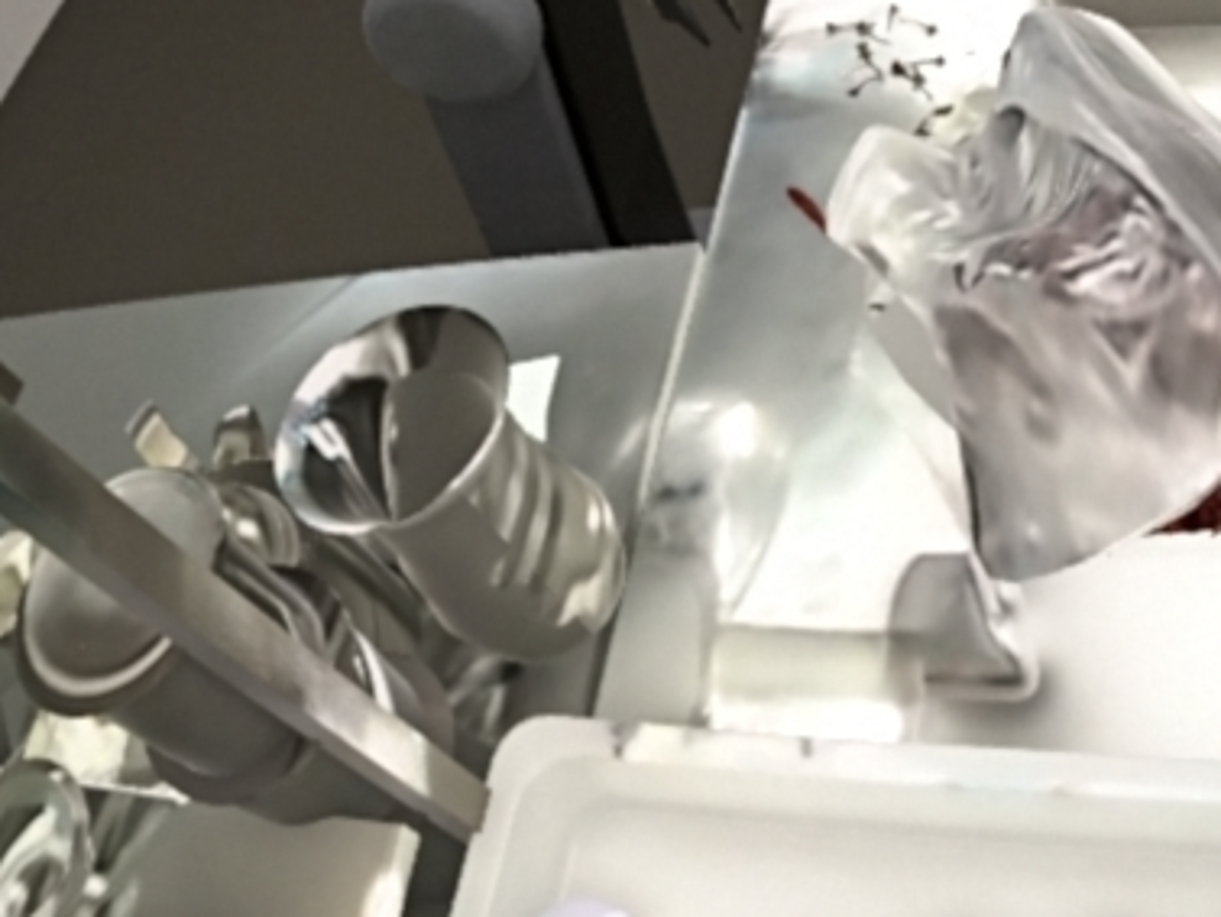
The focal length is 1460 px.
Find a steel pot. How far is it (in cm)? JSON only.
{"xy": [422, 371], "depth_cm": 77.2}
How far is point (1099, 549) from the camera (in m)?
0.673
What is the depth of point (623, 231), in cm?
137.0
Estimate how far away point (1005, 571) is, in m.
0.695
